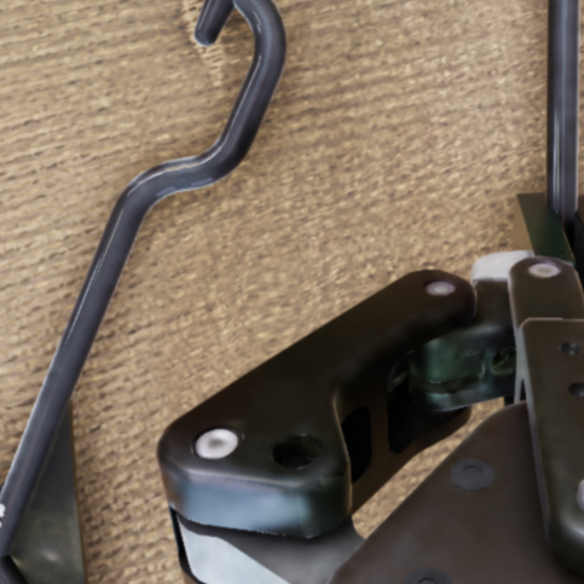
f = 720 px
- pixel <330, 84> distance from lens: 173 millimetres
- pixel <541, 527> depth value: 76 millimetres
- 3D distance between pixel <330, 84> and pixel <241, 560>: 119 millimetres
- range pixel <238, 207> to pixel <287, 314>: 29 millimetres
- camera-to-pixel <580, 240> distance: 142 millimetres
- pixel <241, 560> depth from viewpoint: 88 millimetres
